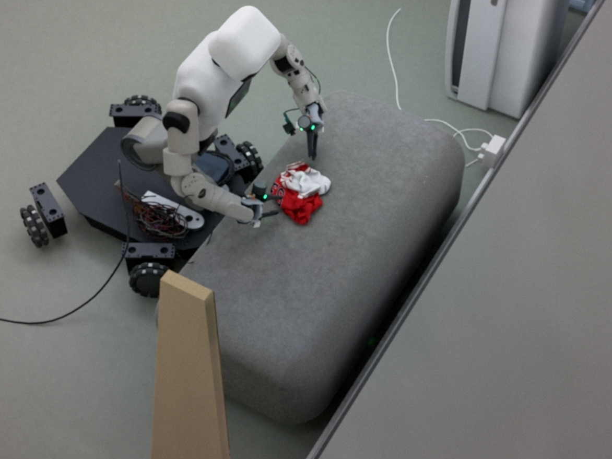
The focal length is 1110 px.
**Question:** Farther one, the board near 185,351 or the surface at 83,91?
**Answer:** The surface at 83,91

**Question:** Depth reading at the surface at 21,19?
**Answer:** About 4.61 m

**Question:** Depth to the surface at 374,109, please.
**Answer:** About 3.72 m

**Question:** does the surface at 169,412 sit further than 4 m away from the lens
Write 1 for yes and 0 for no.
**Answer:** 0

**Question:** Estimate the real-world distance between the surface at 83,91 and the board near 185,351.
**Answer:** About 2.32 m

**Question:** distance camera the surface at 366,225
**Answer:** About 3.42 m

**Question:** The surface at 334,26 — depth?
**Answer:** About 4.58 m

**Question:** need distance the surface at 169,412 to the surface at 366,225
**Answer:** About 1.11 m

